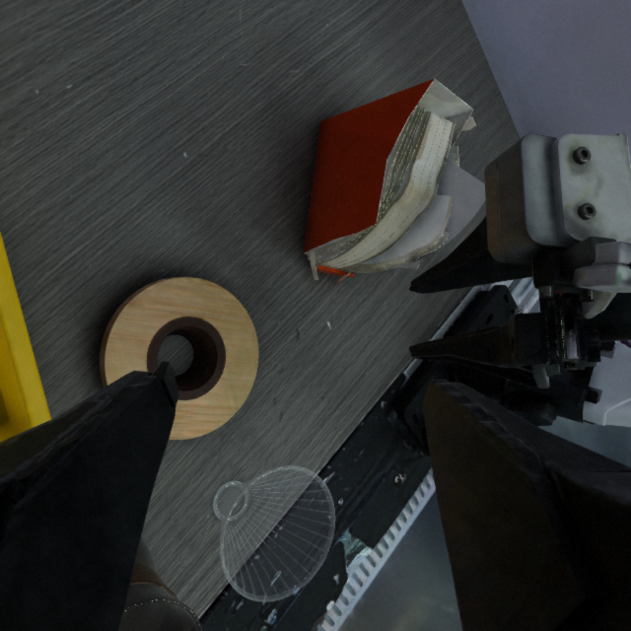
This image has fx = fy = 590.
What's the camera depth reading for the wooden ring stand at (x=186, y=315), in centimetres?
43.1
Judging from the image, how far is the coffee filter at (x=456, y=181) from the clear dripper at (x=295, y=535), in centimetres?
30.1
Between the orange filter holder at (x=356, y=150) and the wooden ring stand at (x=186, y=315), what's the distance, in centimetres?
18.7
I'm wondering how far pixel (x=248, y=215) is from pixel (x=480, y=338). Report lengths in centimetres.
25.2
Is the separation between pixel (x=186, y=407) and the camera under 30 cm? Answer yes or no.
No
